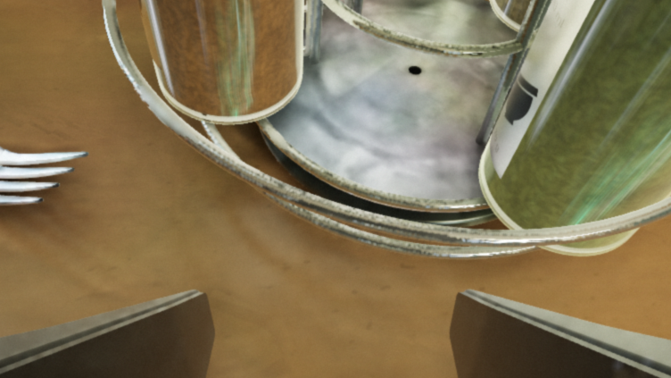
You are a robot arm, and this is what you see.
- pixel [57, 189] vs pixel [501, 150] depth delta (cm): 2.9
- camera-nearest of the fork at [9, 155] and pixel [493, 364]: pixel [493, 364]
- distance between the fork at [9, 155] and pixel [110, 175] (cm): 2.9
